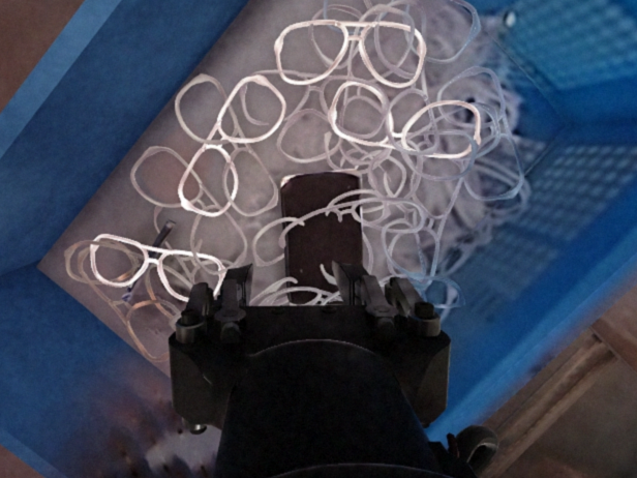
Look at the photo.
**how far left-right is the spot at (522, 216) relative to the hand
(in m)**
0.246 meters right

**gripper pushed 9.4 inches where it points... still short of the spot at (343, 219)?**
No

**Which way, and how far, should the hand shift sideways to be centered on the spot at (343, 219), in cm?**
5.4 centimeters right

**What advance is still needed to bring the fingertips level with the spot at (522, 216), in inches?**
5.6 inches

